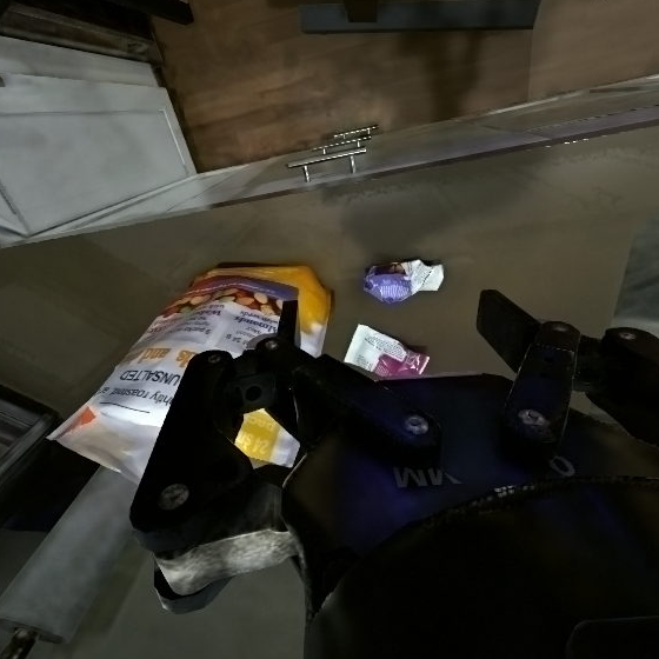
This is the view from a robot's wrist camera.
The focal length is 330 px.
Question: Of point 285,72 and the paper towel roll at 98,516, which is a longer way from the camera?
Answer: point 285,72

Question: Of the cabinet door at 28,130 and point 456,85, which is a longer way from the camera?
Answer: point 456,85

Question: Of point 318,444 and the paper towel holder at 27,637, which is a longer way from the camera?
Answer: the paper towel holder at 27,637

Question: Of point 245,75 and point 354,337, which is a longer way from the camera?
Answer: point 245,75

